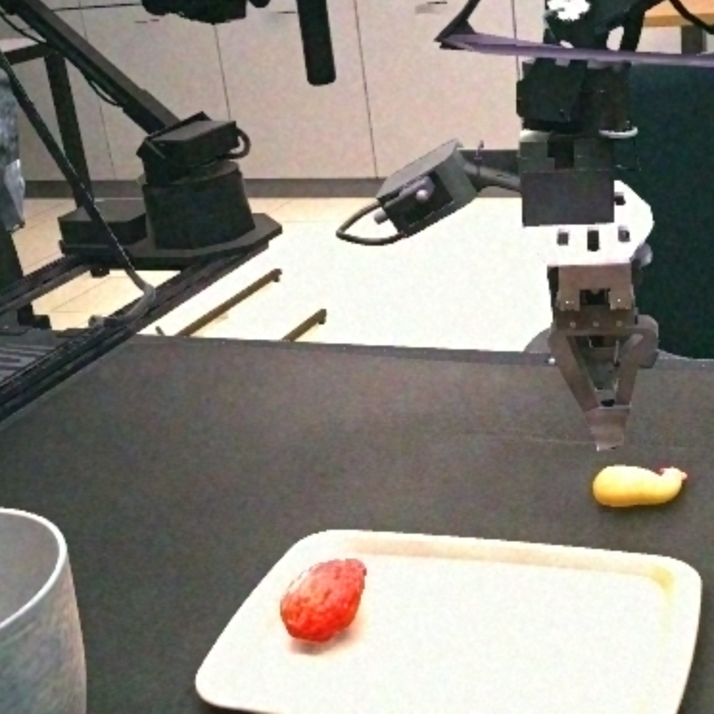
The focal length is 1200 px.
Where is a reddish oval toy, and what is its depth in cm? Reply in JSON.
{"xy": [329, 611], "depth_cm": 57.8}
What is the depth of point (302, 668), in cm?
57.3
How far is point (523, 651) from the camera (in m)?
0.57
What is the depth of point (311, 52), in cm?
111.8
